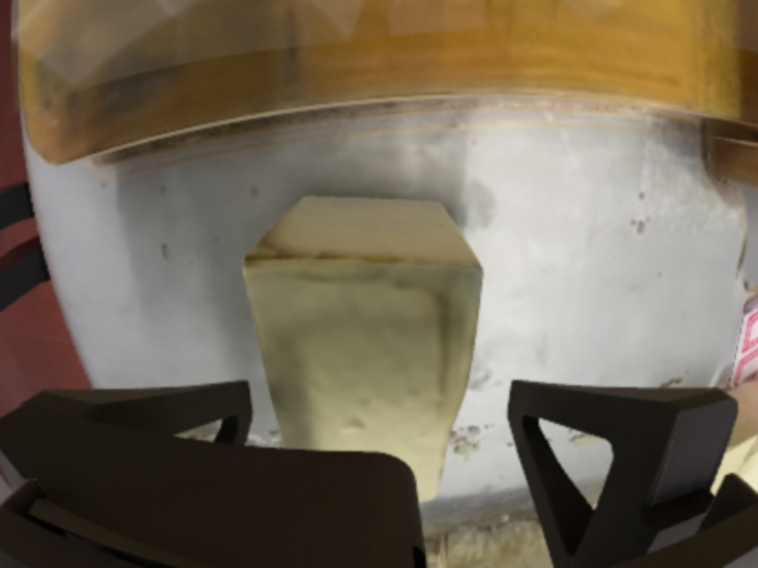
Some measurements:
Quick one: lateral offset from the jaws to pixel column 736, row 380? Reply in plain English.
Lining my fingers up with pixel column 736, row 380 takes a sideways move of 27.3 centimetres to the right.
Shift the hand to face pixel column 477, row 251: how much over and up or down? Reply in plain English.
The sideways and vertical offset from the gripper's axis to pixel column 477, row 251 is 4.1 centimetres to the right and 4.6 centimetres up.
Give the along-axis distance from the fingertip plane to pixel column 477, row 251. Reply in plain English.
Looking down the gripper's axis, the fingertips are behind pixel column 477, row 251 by 4.1 centimetres.
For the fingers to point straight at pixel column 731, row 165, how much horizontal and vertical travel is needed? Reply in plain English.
You point straight at pixel column 731, row 165 after moving 16.6 centimetres to the right and 9.3 centimetres up.
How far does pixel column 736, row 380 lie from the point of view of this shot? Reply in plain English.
The distance from the camera to pixel column 736, row 380 is 19.9 centimetres.
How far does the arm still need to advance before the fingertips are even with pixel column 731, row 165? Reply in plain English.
The approach depth from the fingertips to pixel column 731, row 165 is about 1.6 centimetres.
